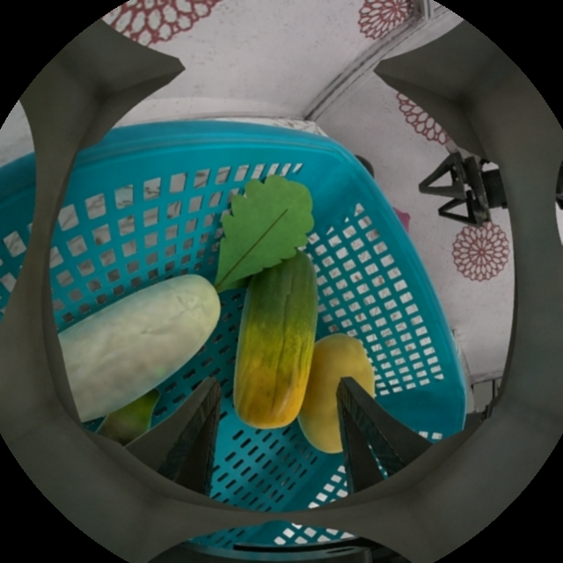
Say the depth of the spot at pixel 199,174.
7.3 inches
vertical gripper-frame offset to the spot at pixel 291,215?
up by 2.8 inches
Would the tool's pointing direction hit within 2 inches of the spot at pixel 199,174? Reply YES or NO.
NO
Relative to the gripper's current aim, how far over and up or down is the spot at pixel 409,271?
right by 3.6 inches, up by 1.4 inches
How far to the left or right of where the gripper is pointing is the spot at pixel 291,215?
right by 0.3 inches
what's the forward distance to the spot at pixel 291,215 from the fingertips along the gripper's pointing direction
2.4 inches
